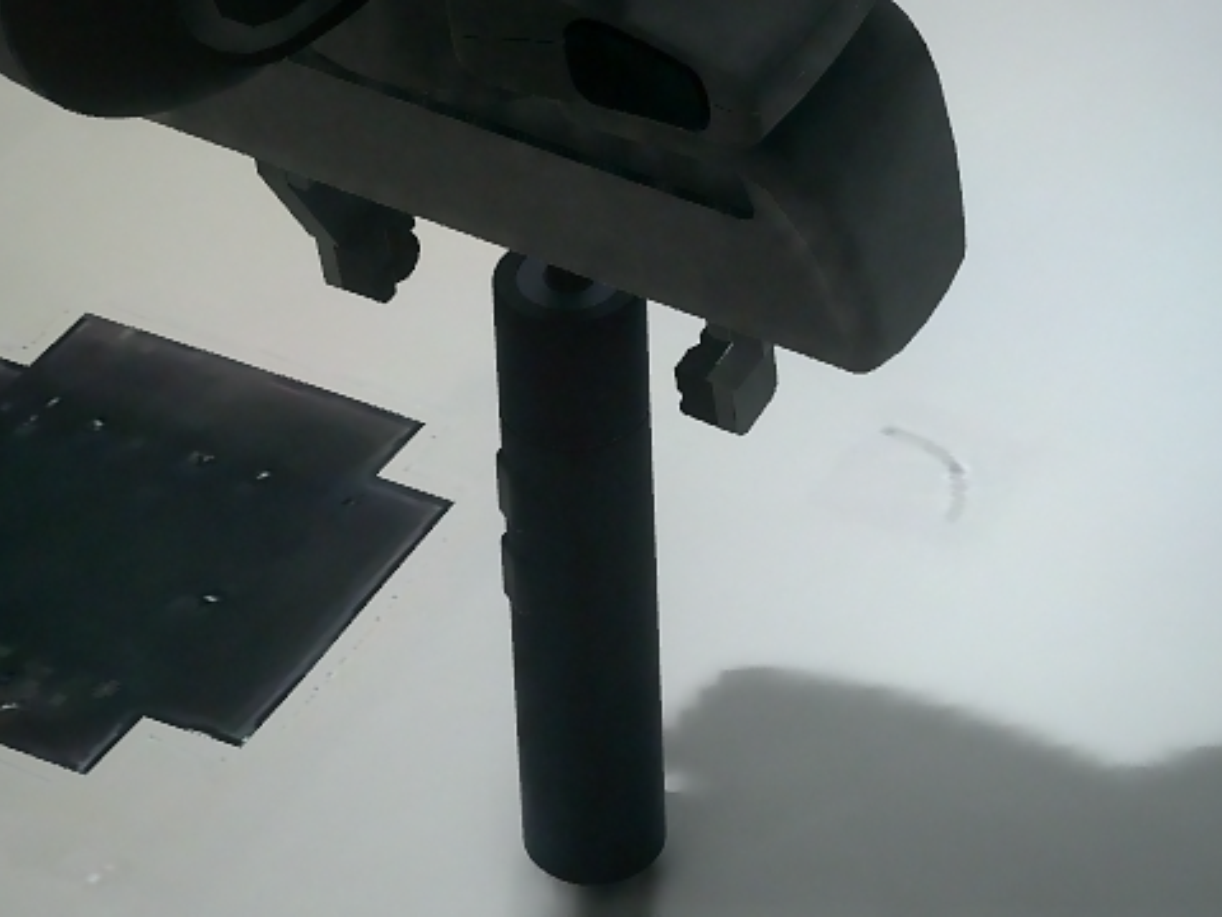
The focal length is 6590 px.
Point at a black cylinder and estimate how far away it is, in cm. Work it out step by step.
Position in the image: (609, 829)
Edge pixels: (501, 570), (656, 564)
Span in pixels = sqrt((656 - 501)**2 + (570 - 564)**2) = 155 px
Physical span ~ 3.5 cm
Distance from the camera = focal length * physical span / span in pixels = 6590 * 3.5 / 155 = 148.8 cm
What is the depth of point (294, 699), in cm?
160.3
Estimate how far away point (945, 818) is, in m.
1.56
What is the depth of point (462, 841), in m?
1.56
